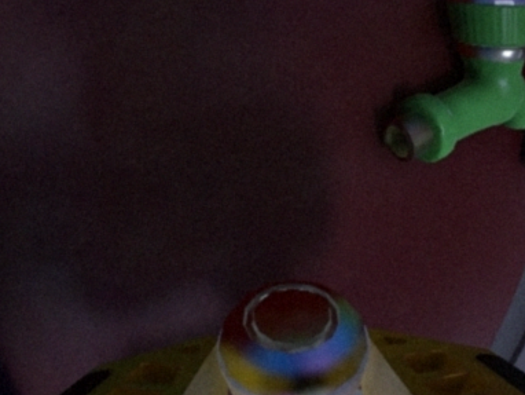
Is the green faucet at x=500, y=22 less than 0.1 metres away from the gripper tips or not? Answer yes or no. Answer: no
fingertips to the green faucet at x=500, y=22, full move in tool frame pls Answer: right 0.086 metres, then up 0.107 metres, then forward 0.052 metres
